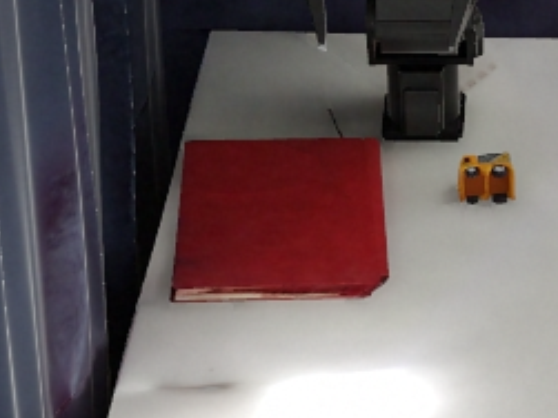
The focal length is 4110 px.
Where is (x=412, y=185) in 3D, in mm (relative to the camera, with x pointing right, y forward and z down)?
(104, 3210, -18)

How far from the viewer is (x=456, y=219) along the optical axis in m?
3.168

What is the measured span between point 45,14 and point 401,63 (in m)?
0.434

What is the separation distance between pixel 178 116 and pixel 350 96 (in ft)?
0.793

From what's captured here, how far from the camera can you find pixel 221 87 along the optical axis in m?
3.347

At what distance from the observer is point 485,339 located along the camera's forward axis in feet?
9.937

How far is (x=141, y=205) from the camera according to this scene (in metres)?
3.400

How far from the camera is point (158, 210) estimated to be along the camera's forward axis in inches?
136.65

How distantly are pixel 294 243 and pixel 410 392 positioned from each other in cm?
20.1

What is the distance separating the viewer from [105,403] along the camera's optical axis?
3097 millimetres

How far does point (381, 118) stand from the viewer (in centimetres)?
329.6

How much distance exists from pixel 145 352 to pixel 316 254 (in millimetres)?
165

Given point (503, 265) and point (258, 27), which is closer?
point (503, 265)

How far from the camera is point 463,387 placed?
2.977m

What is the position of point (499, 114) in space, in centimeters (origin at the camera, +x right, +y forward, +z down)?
(17.6, 329.5, -7.6)
